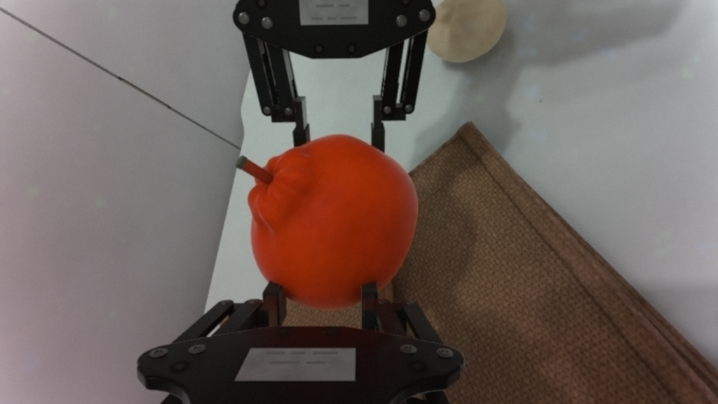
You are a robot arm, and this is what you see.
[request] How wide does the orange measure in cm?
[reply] 7.7 cm
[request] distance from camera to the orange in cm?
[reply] 16.0 cm
